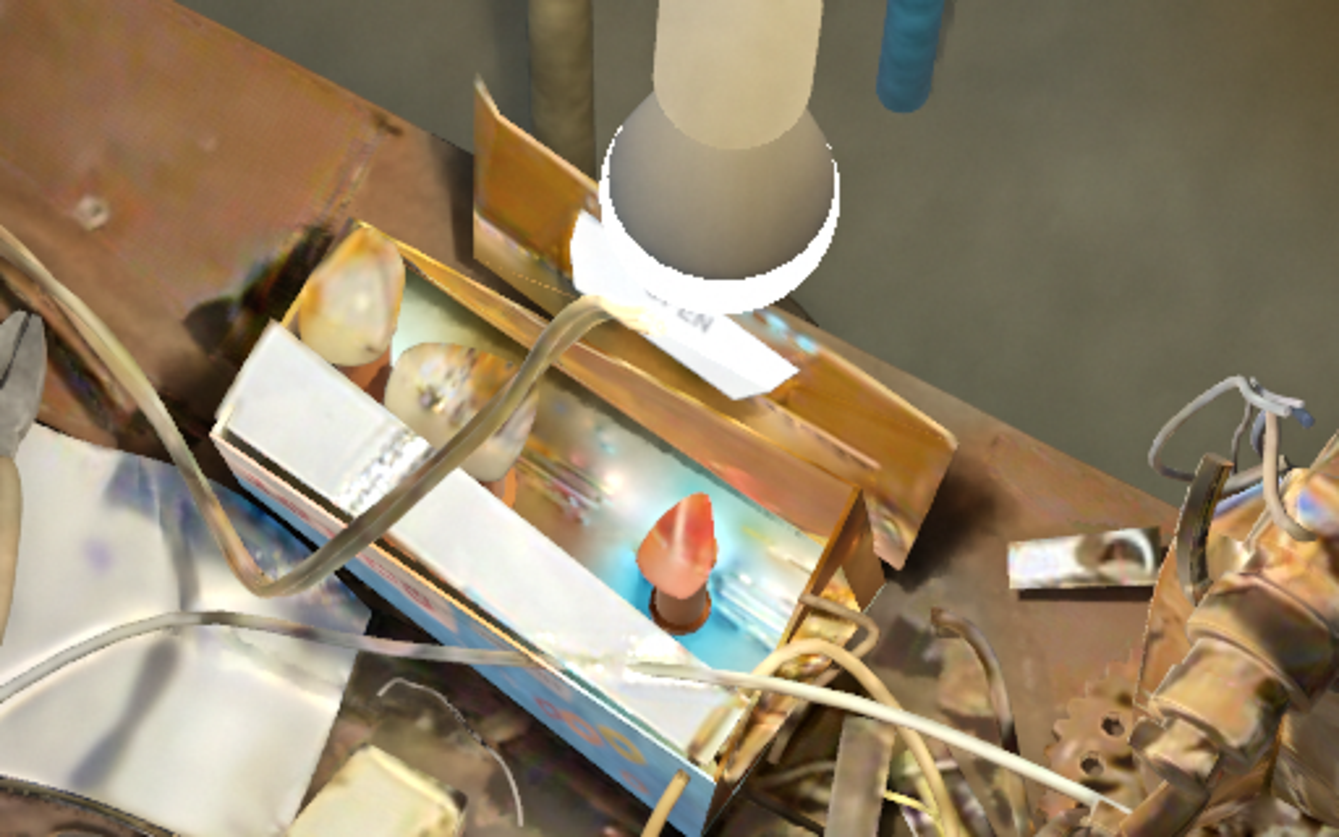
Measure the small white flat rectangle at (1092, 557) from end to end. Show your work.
Physical span ~ 5.0 cm
Opposite edges: (1009, 560), (1160, 555)
Span in pixels = sqrt((1160 - 1009)**2 + (560 - 555)**2) = 151 px
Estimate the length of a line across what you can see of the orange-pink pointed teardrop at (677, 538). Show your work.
Physical span ~ 2.3 cm
Opposite edges: (654, 523), (713, 562)
Span in pixels = sqrt((713 - 654)**2 + (562 - 523)**2) = 71 px
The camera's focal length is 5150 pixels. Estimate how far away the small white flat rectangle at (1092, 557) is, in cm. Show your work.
Depth = focal length * physical span / span in pixels = 5150 * 5.0 / 151 = 170.5 cm
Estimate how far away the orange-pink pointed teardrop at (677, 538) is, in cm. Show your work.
Depth = focal length * physical span / span in pixels = 5150 * 2.3 / 71 = 166.8 cm
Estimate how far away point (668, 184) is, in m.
1.25
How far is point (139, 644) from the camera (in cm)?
167.7
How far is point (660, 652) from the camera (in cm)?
159.8
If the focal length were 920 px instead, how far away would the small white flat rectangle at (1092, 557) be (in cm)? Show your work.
Depth = focal length * physical span / span in pixels = 920 * 5.0 / 151 = 30.5 cm
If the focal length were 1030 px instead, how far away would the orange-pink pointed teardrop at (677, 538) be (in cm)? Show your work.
Depth = focal length * physical span / span in pixels = 1030 * 2.3 / 71 = 33.4 cm
